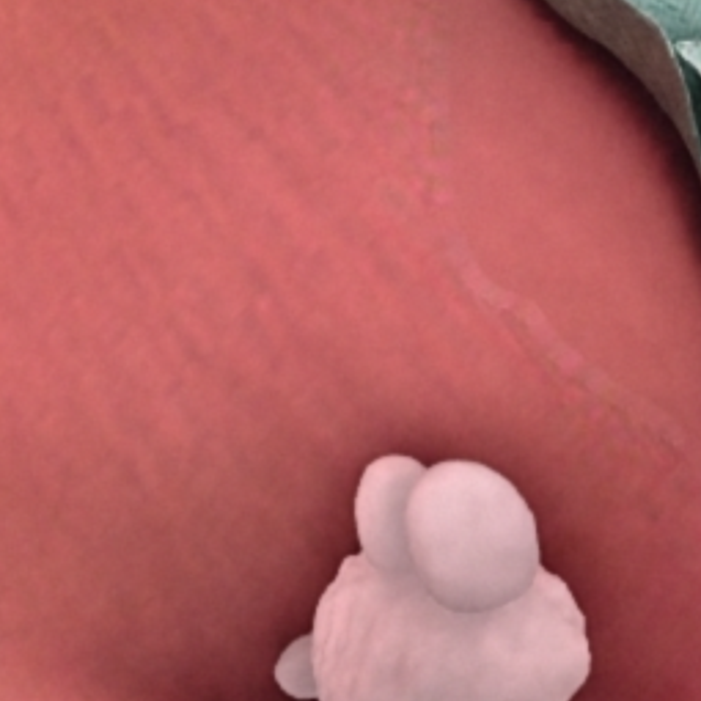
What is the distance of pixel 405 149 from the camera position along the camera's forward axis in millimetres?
119

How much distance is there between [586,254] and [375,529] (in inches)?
2.41

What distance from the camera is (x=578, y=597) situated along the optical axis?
11.9 centimetres

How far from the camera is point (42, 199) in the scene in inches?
4.81

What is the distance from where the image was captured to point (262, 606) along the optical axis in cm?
12.1

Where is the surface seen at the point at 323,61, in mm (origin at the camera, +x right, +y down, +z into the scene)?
(-6, -52, 120)

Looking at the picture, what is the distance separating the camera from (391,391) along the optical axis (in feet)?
0.393

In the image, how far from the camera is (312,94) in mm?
120

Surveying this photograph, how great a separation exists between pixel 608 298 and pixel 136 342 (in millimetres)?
84

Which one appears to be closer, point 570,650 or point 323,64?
point 570,650

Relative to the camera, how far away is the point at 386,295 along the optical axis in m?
0.120

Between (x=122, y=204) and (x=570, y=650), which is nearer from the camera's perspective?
(x=570, y=650)

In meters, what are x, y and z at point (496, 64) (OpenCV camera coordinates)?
(0.026, -0.052, 0.118)

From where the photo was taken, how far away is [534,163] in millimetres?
118

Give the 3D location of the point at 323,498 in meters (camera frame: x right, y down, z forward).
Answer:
(-0.005, 0.026, 0.121)

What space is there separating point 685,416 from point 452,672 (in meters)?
0.065

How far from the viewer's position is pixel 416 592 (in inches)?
3.63

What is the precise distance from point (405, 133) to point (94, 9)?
0.067 meters

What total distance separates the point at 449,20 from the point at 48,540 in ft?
0.404
